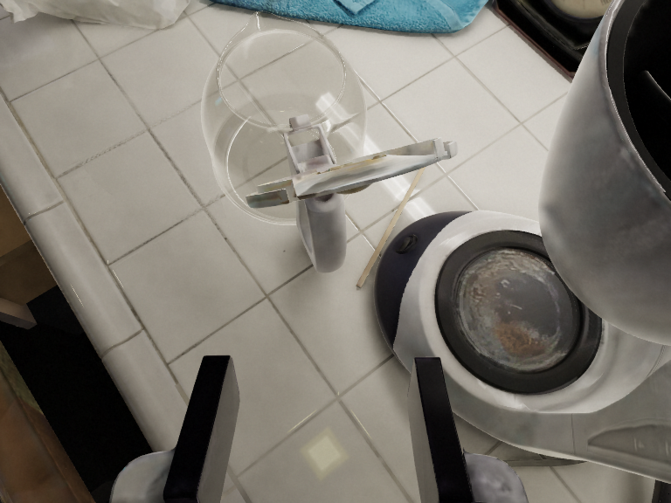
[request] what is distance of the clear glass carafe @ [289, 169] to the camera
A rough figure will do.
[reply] 14 inches.
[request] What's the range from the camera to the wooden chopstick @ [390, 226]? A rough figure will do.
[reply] 18 inches.
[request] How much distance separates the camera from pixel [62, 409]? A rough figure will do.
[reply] 33 inches.
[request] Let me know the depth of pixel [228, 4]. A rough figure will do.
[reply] 21 inches.
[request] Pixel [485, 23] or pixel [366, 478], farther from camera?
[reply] Pixel [485, 23].
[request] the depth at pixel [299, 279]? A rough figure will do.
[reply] 17 inches.
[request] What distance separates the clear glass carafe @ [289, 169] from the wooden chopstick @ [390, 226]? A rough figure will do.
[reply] 5 inches.
